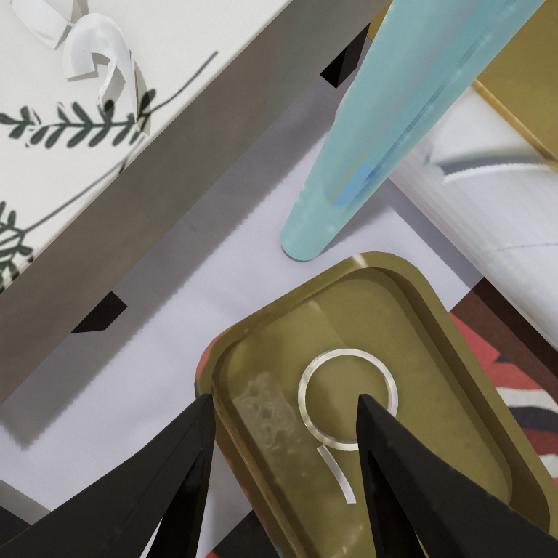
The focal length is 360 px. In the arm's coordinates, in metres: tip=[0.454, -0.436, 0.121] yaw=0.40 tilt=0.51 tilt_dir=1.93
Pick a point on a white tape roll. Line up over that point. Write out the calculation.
White tape roll: pixel (305, 417)
Spot straight below the gripper: (281, 346)
Error right in the image ≈ 0.019 m
Error up in the image ≈ -0.056 m
Image right, in the arm's axes = (cos(yaw), sin(yaw)) = (cos(0.40), sin(0.40)) = (0.921, 0.389)
Image up, in the arm's axes = (-sin(yaw), cos(yaw)) = (-0.389, 0.921)
Move = error right × image right + error up × image up = 0.019 × (0.921, 0.389) + (-0.056) × (-0.389, 0.921) = (0.039, -0.044) m
Target = tip + move = (0.454, -0.436) + (0.039, -0.044) = (0.493, -0.480) m
Distance to move = √(0.039² + (-0.044)²) = 0.059 m
Lined up before the move (within 0.02 m)? 0.059 ≥ 0.02, so no
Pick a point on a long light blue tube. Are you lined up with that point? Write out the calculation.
Long light blue tube: pixel (394, 78)
Spot straight below the gripper: (281, 346)
Error right in the image ≈ 0.039 m
Error up in the image ≈ 0.110 m
Image right, in the arm's axes = (cos(yaw), sin(yaw)) = (cos(0.40), sin(0.40)) = (0.921, 0.389)
Image up, in the arm's axes = (-sin(yaw), cos(yaw)) = (-0.389, 0.921)
Move = error right × image right + error up × image up = 0.039 × (0.921, 0.389) + 0.110 × (-0.389, 0.921) = (-0.007, 0.116) m
Target = tip + move = (0.454, -0.436) + (-0.007, 0.116) = (0.447, -0.320) m
Distance to move = √((-0.007)² + 0.116²) = 0.116 m
Lined up (within 0.02 m)? 0.116 ≥ 0.02, so no
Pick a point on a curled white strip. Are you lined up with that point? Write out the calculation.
Curled white strip: pixel (104, 30)
Spot straight below the gripper: (281, 346)
Error right in the image ≈ -0.063 m
Error up in the image ≈ 0.126 m
Image right, in the arm's axes = (cos(yaw), sin(yaw)) = (cos(0.40), sin(0.40)) = (0.921, 0.389)
Image up, in the arm's axes = (-sin(yaw), cos(yaw)) = (-0.389, 0.921)
Move = error right × image right + error up × image up = -0.063 × (0.921, 0.389) + 0.126 × (-0.389, 0.921) = (-0.107, 0.092) m
Target = tip + move = (0.454, -0.436) + (-0.107, 0.092) = (0.347, -0.344) m
Distance to move = √((-0.107)² + 0.092²) = 0.141 m
Lined up (within 0.02 m)? 0.141 ≥ 0.02, so no
